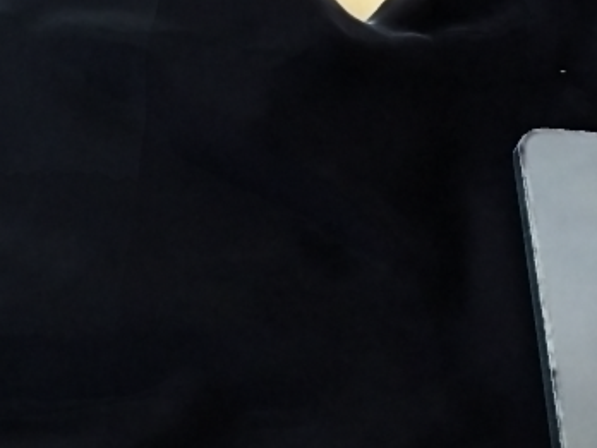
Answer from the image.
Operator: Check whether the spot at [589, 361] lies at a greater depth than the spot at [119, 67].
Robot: No.
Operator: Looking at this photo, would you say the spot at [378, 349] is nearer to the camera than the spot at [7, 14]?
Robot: Yes.
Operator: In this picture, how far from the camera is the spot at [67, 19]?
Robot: 16.8 cm.
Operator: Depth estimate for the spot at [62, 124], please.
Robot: 15.8 cm.
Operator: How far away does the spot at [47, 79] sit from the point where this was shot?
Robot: 16.4 cm.
